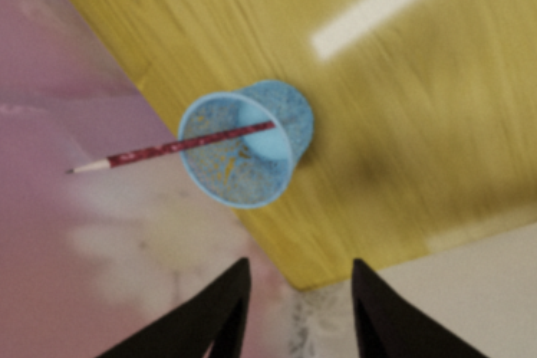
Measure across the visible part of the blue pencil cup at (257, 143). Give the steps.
Real span ~ 12.4 cm
Edges: (182, 162), (314, 130)
Span in pixels = sqrt((314 - 182)**2 + (162 - 130)**2) = 136 px
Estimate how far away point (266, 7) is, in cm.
25.2
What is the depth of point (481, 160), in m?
0.278
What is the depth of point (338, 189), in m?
0.322
